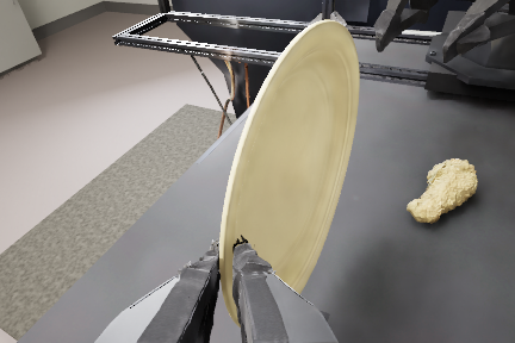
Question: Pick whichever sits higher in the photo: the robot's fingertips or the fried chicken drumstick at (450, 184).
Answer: the fried chicken drumstick at (450, 184)

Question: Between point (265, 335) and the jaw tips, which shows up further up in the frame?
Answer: the jaw tips

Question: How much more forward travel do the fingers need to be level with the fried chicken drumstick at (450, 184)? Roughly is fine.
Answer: approx. 0.18 meters

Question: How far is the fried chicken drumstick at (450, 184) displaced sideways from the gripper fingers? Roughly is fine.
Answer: right 0.20 meters

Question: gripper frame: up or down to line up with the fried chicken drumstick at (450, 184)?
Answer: down

